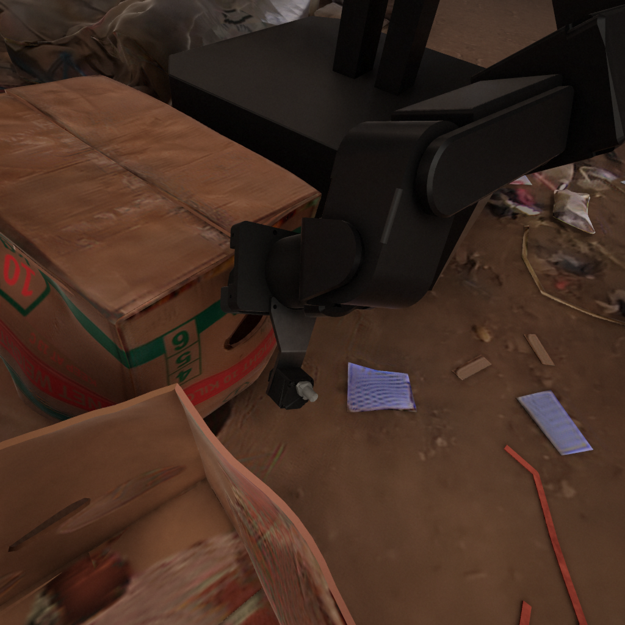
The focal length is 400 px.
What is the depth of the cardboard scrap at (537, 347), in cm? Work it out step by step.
Real size ≈ 6.5 cm
Endpoints: (529, 334), (548, 364)
Size in pixels = √((548 - 529)² + (364 - 334)²) = 36 px
Depth = focal length · real size / size in pixels = 400 · 6.5 / 36 = 72.2 cm
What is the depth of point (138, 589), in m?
0.405
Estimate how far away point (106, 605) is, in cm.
39.6
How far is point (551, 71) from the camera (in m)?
0.272
